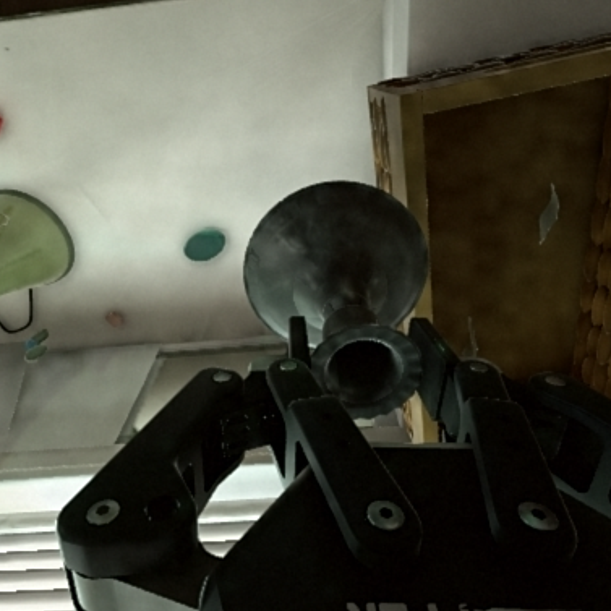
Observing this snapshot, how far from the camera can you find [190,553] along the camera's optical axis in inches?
2.98

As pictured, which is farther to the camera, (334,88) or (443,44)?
(334,88)

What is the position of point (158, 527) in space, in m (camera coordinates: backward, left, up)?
(-0.072, 0.025, -0.037)

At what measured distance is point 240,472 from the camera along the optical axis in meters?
0.426

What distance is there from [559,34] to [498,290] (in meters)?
0.200

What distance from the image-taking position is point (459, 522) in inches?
3.13

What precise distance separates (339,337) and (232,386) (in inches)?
1.78

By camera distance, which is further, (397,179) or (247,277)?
(397,179)

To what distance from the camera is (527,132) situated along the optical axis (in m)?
0.349

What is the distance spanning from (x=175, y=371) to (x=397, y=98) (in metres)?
0.517

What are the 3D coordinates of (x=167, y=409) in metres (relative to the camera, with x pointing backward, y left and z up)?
(-0.102, 0.033, -0.024)

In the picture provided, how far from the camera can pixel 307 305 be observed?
206 mm

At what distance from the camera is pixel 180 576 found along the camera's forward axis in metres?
0.073

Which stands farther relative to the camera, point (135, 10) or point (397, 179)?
point (135, 10)

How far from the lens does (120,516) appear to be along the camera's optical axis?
7.3cm

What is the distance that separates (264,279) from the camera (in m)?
0.216

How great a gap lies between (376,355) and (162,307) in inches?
21.40
